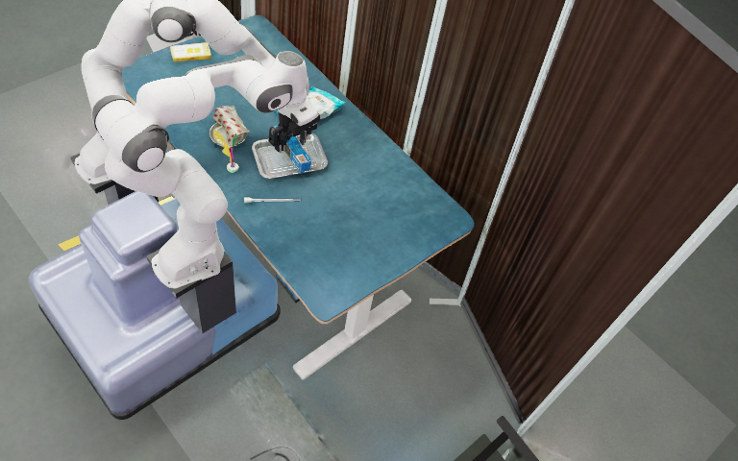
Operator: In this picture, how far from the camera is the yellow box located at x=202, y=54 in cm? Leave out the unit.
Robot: 279
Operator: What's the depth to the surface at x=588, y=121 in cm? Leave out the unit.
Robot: 198
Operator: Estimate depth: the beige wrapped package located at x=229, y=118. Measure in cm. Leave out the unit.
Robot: 255
